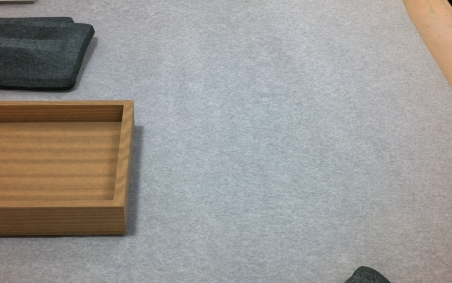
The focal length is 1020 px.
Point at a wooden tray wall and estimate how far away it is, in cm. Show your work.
Location: (16, 112)
Opposite edges: (67, 100), (67, 122)
Span in the image = 122 − 100 = 22 px
Physical span ≈ 1.9 cm
Depth = focal length × physical span ÷ span in the image = 1020 × 1.9 ÷ 22 = 88.1 cm
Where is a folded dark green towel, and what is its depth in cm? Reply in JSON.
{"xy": [49, 49], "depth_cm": 98.4}
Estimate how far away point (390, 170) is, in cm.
83.8
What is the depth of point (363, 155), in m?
0.86
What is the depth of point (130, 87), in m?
0.96
